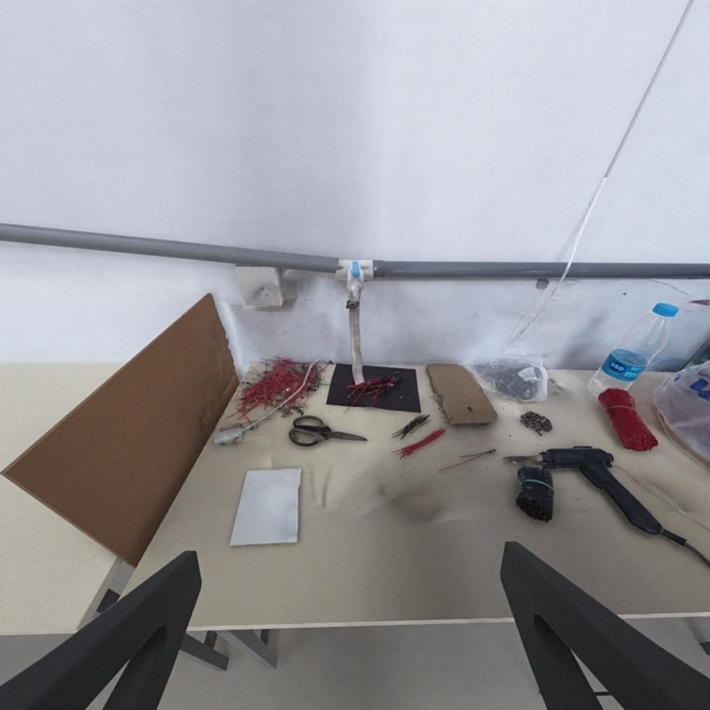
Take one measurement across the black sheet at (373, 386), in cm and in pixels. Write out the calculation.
True size ≈ 20.5 cm
Opposite edges: (331, 383), (417, 391)
Apparent size = √((417 - 331)² + (391 - 383)²) = 86 px
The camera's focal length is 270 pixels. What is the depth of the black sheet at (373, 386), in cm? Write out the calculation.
Distance from the camera = focal length · true size / apparent size = 270 · 20.5 / 86 = 64.4 cm
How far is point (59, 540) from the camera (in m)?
0.39
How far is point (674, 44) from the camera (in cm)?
38.9
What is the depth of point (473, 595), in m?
0.35
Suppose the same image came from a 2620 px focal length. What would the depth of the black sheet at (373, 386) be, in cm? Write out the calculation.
Distance from the camera = focal length · true size / apparent size = 2620 · 20.5 / 86 = 624.5 cm
